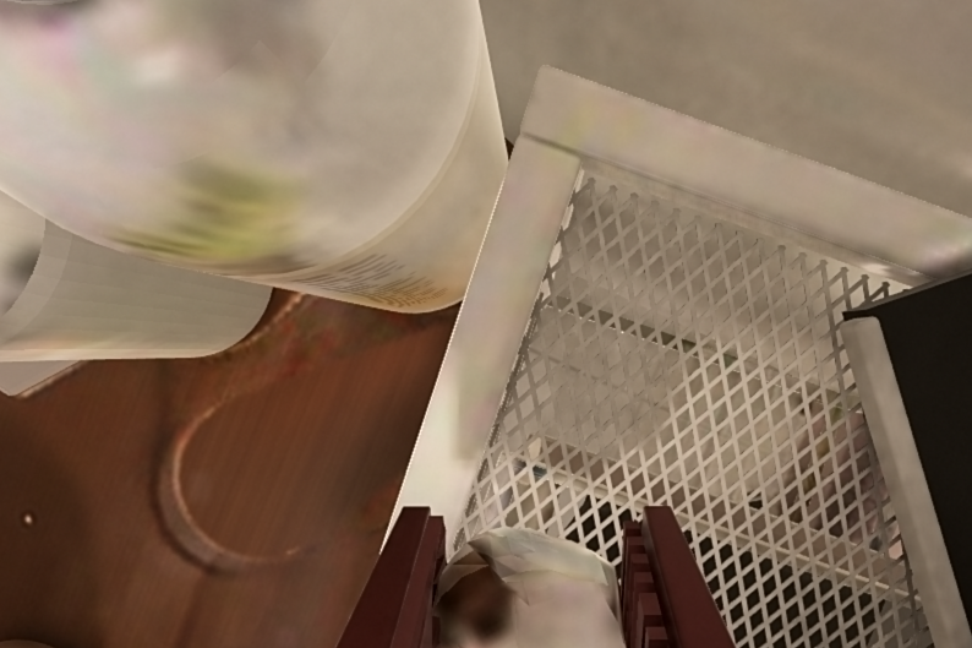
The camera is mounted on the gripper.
(1) From fingertips to the white mesh container @ <459, 446>, what's the distance (meters)?
Solution: 0.040m
